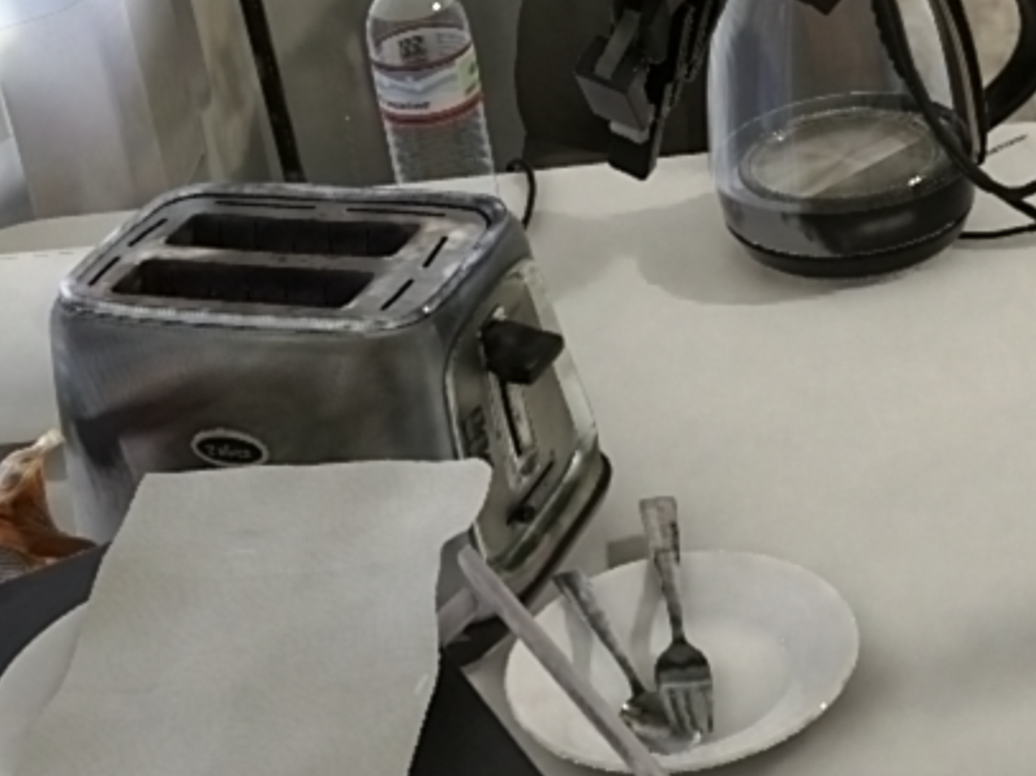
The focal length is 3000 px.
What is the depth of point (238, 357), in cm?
145.4
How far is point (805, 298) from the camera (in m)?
1.781
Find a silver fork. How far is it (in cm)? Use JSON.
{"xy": [675, 660], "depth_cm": 144.6}
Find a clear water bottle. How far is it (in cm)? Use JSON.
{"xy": [431, 113], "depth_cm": 183.7}
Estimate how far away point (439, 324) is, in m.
1.440
